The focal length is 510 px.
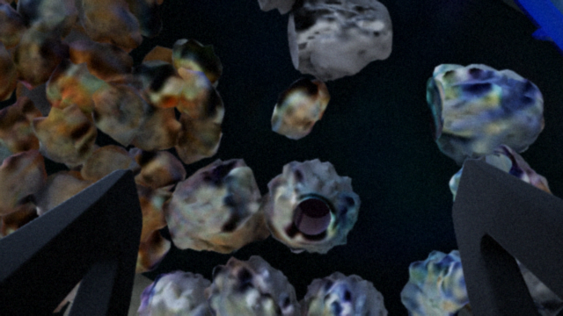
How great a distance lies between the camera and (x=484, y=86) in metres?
0.196

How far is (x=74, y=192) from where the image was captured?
0.196m

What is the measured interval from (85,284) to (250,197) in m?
0.119

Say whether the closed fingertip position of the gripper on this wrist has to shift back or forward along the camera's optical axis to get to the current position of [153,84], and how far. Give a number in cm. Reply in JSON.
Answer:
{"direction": "forward", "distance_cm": 9.8}

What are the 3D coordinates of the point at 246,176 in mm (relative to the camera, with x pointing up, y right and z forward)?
(-8, -14, 205)

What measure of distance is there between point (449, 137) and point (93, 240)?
0.528 feet

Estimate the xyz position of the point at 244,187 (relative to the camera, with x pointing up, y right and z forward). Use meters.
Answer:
(-0.012, -0.015, 0.205)

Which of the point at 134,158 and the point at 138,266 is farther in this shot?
the point at 138,266

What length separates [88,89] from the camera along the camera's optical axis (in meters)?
0.196

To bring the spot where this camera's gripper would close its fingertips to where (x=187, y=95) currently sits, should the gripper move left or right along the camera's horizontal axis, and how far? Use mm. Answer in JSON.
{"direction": "left", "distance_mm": 41}

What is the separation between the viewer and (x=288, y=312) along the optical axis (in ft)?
0.683

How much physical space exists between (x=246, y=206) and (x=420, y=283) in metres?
0.085

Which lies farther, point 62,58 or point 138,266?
point 138,266

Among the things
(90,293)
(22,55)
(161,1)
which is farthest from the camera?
(161,1)

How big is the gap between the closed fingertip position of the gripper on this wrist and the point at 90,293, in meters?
0.042

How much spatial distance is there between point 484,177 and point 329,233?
0.118 m

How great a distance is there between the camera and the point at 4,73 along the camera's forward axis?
18.7 cm

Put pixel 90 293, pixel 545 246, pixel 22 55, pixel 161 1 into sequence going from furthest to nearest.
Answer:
1. pixel 161 1
2. pixel 22 55
3. pixel 90 293
4. pixel 545 246

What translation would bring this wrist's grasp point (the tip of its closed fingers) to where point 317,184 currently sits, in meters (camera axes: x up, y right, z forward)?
(-0.004, 0.011, 0.105)

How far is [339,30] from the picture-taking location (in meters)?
0.198

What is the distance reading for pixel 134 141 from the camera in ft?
0.695

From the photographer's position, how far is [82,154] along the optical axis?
0.198 meters

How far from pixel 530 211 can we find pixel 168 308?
167mm

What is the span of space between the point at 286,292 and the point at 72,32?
0.455 feet

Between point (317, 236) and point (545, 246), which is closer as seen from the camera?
point (545, 246)

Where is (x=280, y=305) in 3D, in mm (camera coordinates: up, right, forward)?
(-60, -1, 210)

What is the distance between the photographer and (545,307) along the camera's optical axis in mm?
203
